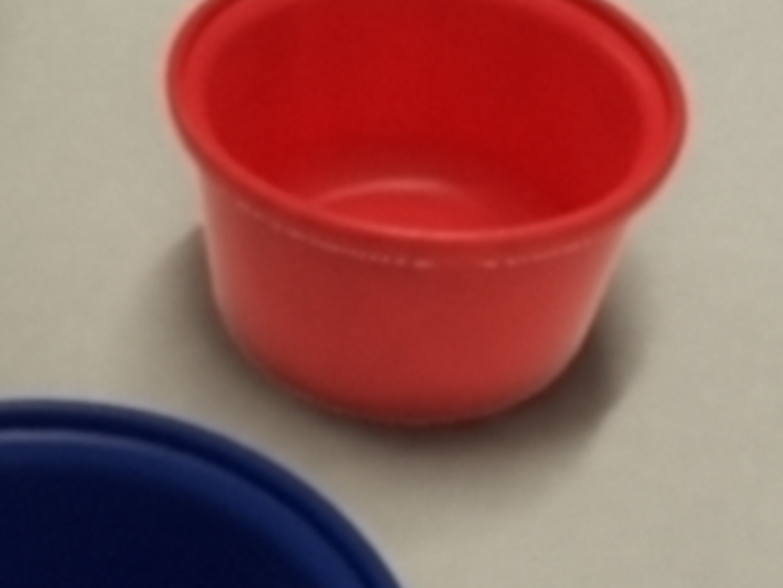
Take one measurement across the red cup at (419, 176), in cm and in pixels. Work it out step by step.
Actual size ~ 6.6 cm
Edges: (206, 230), (687, 109)
Apparent size = sqrt((687 - 206)**2 + (230 - 109)**2) = 496 px
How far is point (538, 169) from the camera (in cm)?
23.2
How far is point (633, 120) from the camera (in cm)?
20.7
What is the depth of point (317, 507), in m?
0.14
